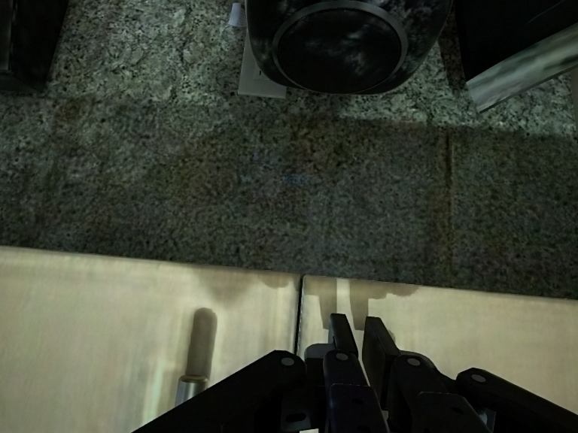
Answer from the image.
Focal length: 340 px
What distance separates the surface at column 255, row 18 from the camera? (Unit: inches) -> ~14.1 inches.
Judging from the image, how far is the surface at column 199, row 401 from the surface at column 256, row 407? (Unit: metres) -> ~0.016 metres.
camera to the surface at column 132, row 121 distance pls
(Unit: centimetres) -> ~52.6 centimetres.
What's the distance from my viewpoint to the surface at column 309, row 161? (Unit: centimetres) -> ~51.0 centimetres.
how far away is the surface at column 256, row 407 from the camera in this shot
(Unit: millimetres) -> ~92 millimetres.
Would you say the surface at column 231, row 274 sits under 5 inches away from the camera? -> No.
